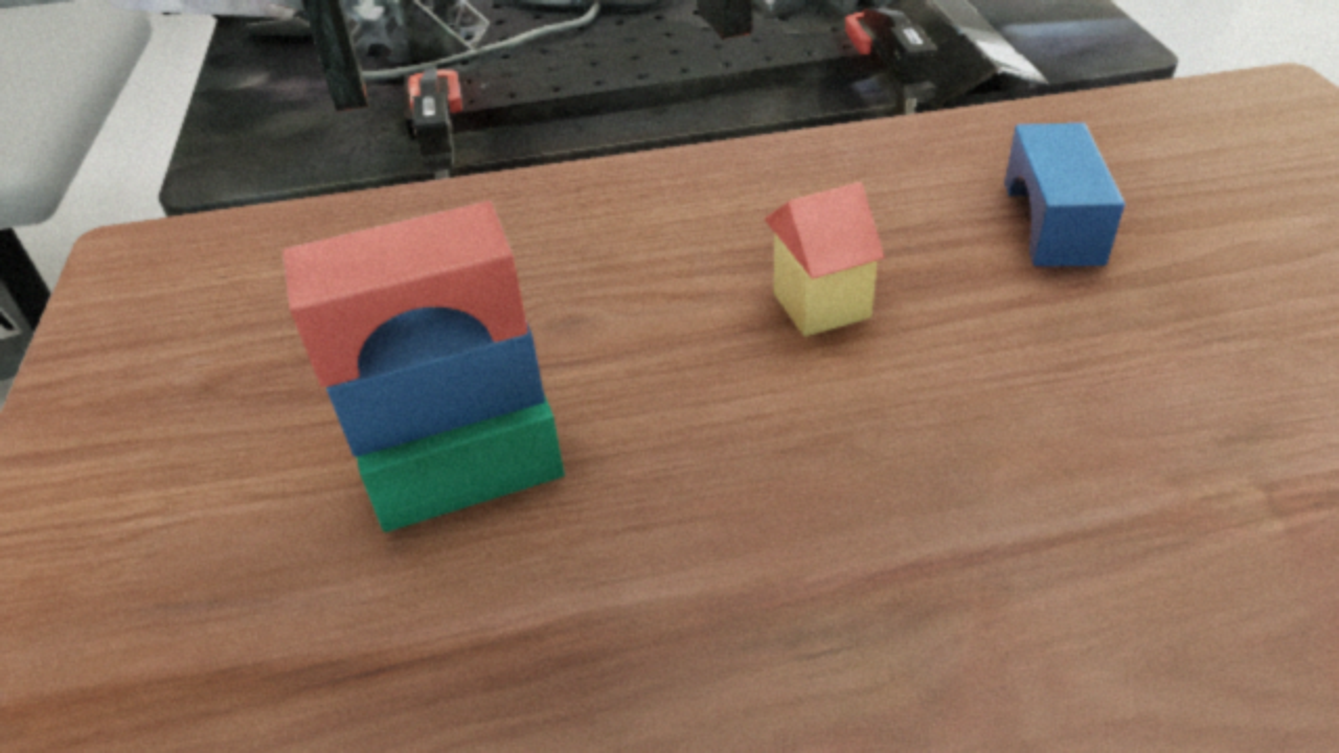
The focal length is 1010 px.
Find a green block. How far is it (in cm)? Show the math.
Location: (467, 467)
Opposite edges: (368, 496), (558, 435)
Apparent size = √((558 - 368)² + (496 - 435)²) = 200 px
Real size ≈ 6.0 cm
Distance from the camera = focal length × real size / apparent size = 1010 × 6.0 / 200 = 30.3 cm
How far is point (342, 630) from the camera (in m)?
0.295
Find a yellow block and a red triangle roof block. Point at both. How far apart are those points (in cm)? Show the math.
Yellow block: pixel (804, 306), depth ≈ 36.6 cm
Red triangle roof block: pixel (804, 229), depth ≈ 35.3 cm
Offset in the image plane ≈ 2.6 cm
Depth offset = 36.6 - 35.3 = 1.3 cm
Distance = √(offset in the image plane² + depth offset²) = √(2.6² + 1.3²) = 2.9 cm
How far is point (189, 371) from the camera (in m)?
0.381
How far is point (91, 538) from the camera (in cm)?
32.5
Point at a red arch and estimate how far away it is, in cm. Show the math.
Location: (362, 279)
Opposite edges: (295, 320), (514, 265)
Apparent size = √((514 - 295)² + (320 - 265)²) = 226 px
Real size ≈ 5.9 cm
Distance from the camera = focal length × real size / apparent size = 1010 × 5.9 / 226 = 26.4 cm
